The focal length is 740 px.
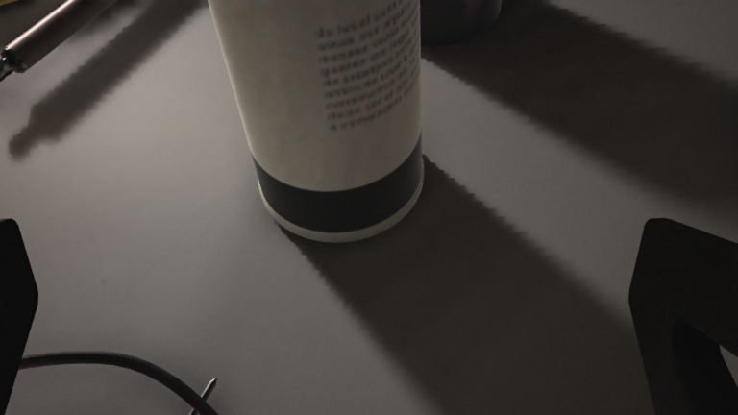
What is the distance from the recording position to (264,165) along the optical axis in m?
0.210

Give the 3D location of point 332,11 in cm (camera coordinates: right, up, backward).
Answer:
(-0.8, 4.2, -15.9)

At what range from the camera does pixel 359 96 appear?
18.1 centimetres

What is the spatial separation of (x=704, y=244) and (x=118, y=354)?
0.145 m

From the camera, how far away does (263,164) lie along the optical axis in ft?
0.689

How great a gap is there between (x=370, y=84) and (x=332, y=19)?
2.3cm

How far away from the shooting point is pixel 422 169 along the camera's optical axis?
0.236m

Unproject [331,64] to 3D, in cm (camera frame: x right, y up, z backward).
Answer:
(-0.9, 3.3, -17.1)

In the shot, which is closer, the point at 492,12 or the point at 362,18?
the point at 362,18

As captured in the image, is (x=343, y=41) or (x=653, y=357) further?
(x=343, y=41)

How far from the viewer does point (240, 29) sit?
0.168 m

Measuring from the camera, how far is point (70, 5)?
0.281m

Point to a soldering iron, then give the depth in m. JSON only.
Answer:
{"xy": [79, 16], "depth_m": 0.282}

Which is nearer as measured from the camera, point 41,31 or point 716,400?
point 716,400

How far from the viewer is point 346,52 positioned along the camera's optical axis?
0.169 metres

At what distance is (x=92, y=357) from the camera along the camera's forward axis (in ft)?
0.591
